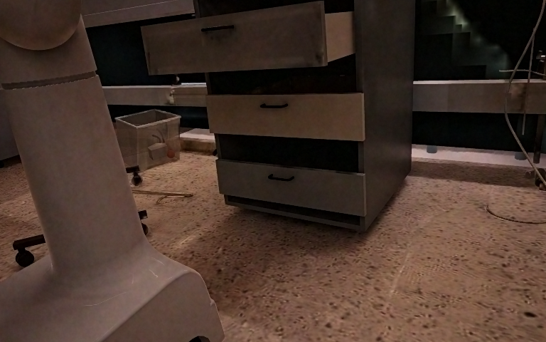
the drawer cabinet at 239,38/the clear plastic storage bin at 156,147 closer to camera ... drawer cabinet
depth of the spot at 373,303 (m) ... 1.05
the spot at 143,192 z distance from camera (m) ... 1.95
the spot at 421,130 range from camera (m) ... 1.78
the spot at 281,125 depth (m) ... 1.30
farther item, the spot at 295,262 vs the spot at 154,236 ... spot at 154,236
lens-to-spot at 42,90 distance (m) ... 0.62
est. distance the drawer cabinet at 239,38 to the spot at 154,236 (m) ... 0.86
